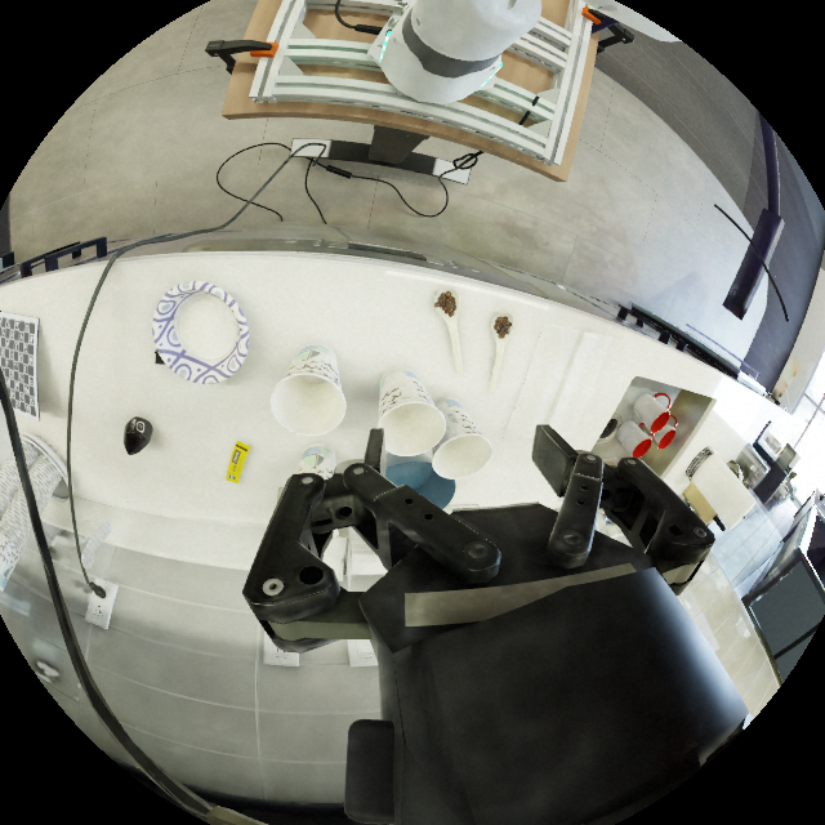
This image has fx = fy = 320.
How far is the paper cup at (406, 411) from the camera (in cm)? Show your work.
Physical size ≈ 13.1 cm
Endpoints: (390, 370), (422, 453)
Size in the image = √((422 − 390)² + (453 − 370)²) = 89 px
Depth = focal length × physical size / size in the image = 320 × 13.1 / 89 = 47.1 cm
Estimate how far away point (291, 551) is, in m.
0.074
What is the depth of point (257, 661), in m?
0.416
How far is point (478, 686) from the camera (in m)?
0.031
